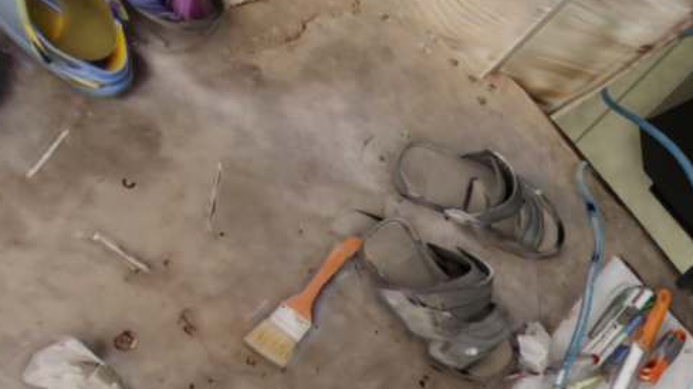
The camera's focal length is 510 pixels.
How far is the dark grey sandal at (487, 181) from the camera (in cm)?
60.4
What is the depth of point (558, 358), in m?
0.657
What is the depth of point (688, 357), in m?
0.700
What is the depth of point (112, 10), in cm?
57.0
